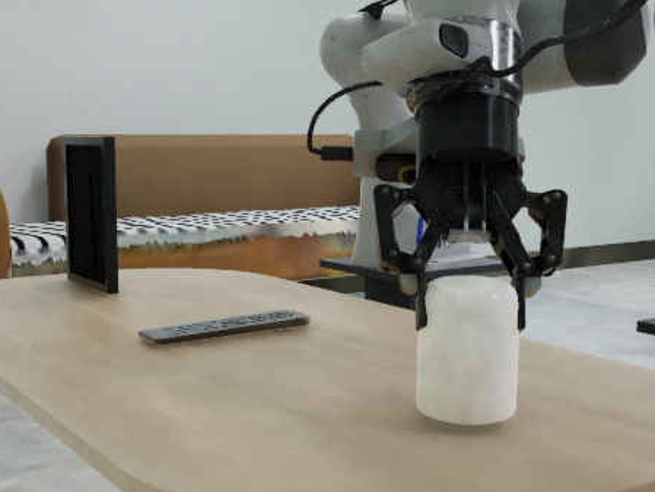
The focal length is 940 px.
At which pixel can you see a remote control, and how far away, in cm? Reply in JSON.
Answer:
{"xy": [234, 326], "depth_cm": 95.9}

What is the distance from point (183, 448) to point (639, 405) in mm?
353

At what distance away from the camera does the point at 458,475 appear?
1.883 feet

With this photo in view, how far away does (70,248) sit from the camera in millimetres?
1312

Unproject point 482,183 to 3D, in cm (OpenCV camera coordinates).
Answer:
(10.9, -4.4, 67.2)

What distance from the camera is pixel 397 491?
1.794 ft

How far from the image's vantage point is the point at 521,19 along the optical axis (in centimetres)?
77.0

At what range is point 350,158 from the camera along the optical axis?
0.791 m

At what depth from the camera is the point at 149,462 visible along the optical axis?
0.590 meters

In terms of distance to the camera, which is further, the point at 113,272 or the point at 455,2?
the point at 113,272

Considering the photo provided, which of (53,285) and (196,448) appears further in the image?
(53,285)

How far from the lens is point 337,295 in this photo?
120.6 cm

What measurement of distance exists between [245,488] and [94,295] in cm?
69.8

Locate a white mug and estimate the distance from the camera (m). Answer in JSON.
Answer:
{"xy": [482, 313], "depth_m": 0.638}

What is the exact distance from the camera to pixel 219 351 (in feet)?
2.936

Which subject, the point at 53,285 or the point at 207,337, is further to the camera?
the point at 53,285

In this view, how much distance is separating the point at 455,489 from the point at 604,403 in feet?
0.749

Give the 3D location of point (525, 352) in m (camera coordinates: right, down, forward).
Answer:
(0.188, 0.101, 0.899)

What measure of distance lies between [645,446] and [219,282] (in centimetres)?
77.0
